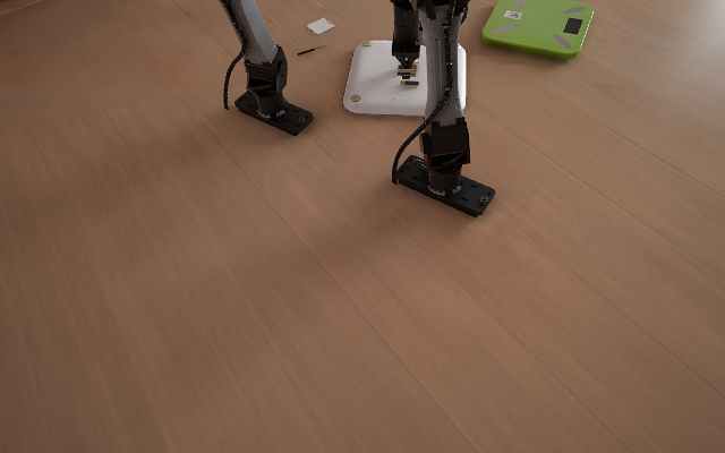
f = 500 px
Depth to the green bathroom scale at pixel (525, 28), please. Use centimetres. Maybe 131.5 centimeters.
Straight-line distance, the green bathroom scale at pixel (525, 28) to the surface at (76, 256) in centimetres? roughly 119.9 centimeters
what is distance between the surface at (179, 290) and the surface at (437, 143)
Use centimetres. Looks like 54.9 centimeters.
Depth reading at the surface at (179, 290) in centimetres? 92.3 centimeters from the camera.
Which object lies further away from the lens, the surface at (520, 304) or the surface at (60, 219)? It would be the surface at (60, 219).
Say whether the surface at (518, 415) is located less than 200 centimeters from the camera that shot this. Write 1 for yes and 0 for no. 1
Any idea how far the surface at (60, 219) is from the surface at (614, 395) in centimetres? Close to 109.5 centimeters.
